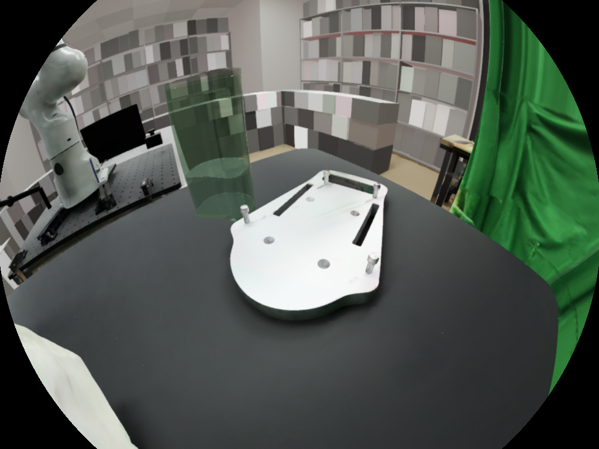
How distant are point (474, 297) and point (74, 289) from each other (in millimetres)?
575

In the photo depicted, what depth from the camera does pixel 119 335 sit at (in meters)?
0.149

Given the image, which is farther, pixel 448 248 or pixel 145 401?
pixel 448 248

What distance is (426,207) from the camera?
12.82 inches

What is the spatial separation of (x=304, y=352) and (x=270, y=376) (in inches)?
1.46

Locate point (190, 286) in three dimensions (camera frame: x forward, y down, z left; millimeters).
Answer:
(212, 72, 126)

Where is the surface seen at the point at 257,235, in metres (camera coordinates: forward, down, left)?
(0.245, 0.013, 0.051)

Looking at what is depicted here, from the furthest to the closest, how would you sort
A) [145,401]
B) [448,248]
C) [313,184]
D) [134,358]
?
[313,184]
[448,248]
[134,358]
[145,401]

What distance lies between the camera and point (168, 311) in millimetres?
184

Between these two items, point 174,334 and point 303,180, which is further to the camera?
point 303,180

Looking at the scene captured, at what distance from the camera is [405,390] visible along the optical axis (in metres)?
0.122

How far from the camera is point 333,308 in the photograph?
0.612 ft

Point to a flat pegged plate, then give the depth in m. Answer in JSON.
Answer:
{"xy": [289, 252], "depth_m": 0.223}

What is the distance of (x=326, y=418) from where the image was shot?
112mm

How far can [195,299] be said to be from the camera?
199 mm

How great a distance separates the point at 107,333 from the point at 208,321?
142mm

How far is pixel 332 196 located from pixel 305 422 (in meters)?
0.283

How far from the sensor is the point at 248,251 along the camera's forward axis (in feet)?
0.739
